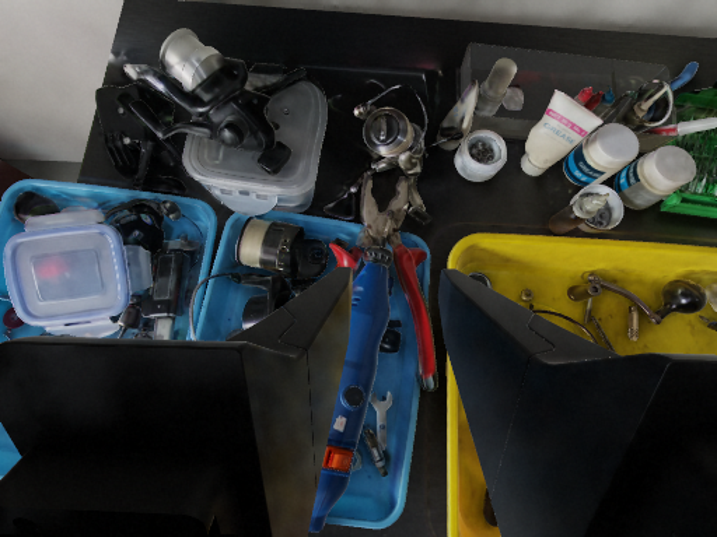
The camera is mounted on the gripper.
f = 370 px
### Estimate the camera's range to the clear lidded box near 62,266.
Around 31.3 centimeters

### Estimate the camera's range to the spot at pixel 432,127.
Around 41.3 centimeters

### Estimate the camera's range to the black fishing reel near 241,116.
Around 28.7 centimeters

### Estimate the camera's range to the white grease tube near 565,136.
Around 35.2 centimeters

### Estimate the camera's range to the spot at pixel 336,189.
Around 39.1 centimeters

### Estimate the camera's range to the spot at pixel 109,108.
Around 38.1 centimeters

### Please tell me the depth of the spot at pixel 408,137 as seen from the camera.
Around 31.9 centimeters

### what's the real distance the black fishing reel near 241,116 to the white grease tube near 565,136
Around 29.5 centimeters

